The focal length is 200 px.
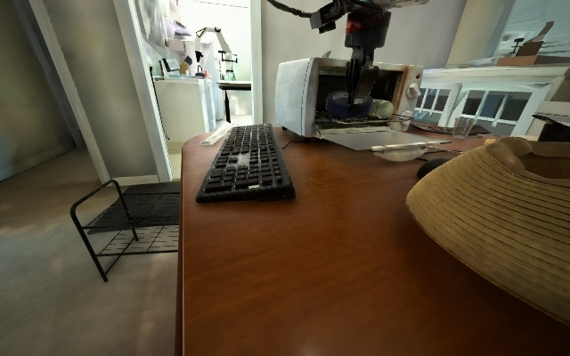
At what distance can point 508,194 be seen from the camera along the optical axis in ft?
0.471

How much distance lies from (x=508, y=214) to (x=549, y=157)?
0.535 ft

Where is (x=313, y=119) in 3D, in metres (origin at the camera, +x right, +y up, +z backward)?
(0.070, 0.146, -0.506)

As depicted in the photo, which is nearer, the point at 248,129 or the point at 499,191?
the point at 499,191

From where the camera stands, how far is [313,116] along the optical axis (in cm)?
50.3

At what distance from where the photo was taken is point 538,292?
0.359ft

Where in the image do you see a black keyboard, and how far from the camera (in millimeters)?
[261,162], 360 millimeters

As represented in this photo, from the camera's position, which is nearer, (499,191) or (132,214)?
(499,191)

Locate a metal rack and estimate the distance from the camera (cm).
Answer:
(78, 224), 86.8 cm

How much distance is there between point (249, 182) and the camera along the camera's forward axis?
283 mm

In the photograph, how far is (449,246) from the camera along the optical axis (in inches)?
6.06

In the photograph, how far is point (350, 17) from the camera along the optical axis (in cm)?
35.8

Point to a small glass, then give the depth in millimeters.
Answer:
[460,129], 651 millimeters

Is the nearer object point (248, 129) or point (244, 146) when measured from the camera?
point (244, 146)

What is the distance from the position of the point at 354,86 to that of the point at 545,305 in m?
0.394

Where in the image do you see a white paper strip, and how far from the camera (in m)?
(223, 128), 0.654 m

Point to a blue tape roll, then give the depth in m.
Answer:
(340, 101), 0.527 m

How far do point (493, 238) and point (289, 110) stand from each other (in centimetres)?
51.0

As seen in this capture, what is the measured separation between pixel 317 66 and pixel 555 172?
0.405 m

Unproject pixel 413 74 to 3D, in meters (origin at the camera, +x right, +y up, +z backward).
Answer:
(0.356, 0.287, -0.561)

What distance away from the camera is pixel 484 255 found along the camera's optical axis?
133mm

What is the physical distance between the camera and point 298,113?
1.706ft
